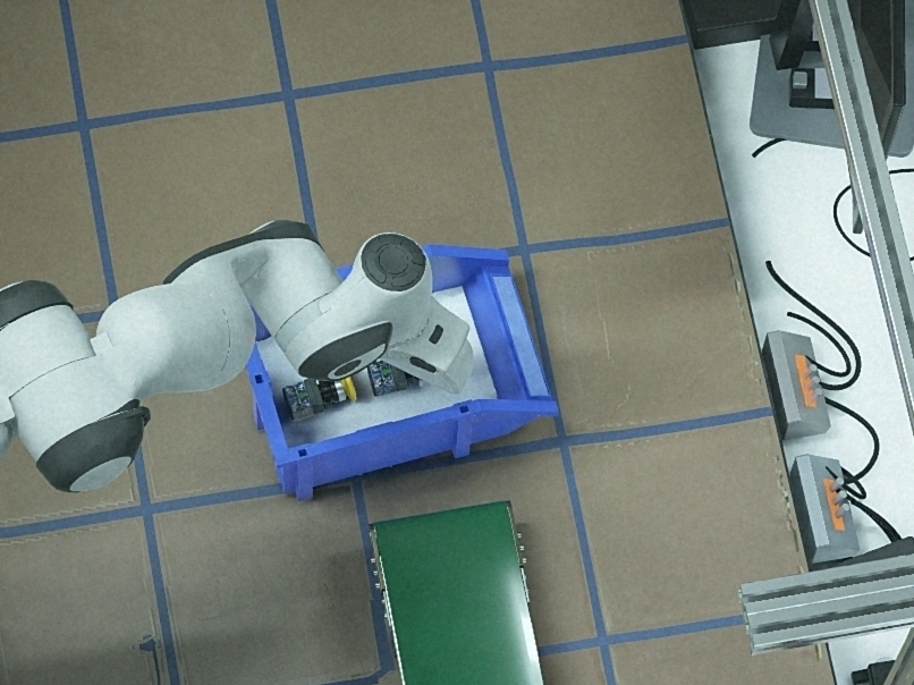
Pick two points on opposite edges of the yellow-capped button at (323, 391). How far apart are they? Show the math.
True span ≈ 7.8 cm
Opposite edges: (287, 404), (352, 382)
Apparent span = √((352 − 287)² + (404 − 382)²) = 69 px
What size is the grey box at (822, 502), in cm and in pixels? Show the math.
True span ≈ 12.4 cm
Opposite edges: (812, 454), (835, 559)
Apparent span = √((835 − 812)² + (559 − 454)²) = 107 px
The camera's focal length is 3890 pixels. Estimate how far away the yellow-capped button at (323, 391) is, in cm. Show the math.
Distance from the camera = focal length × true span / apparent span = 3890 × 7.8 / 69 = 439.7 cm
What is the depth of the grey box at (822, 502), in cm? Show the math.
Distance from the camera = focal length × true span / apparent span = 3890 × 12.4 / 107 = 450.8 cm
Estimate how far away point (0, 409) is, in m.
3.80
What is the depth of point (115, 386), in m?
3.81
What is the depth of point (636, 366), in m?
4.50
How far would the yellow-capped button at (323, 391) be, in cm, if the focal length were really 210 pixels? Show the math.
Distance from the camera = focal length × true span / apparent span = 210 × 7.8 / 69 = 23.7 cm
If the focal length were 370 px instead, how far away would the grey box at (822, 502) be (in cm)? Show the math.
Distance from the camera = focal length × true span / apparent span = 370 × 12.4 / 107 = 42.9 cm
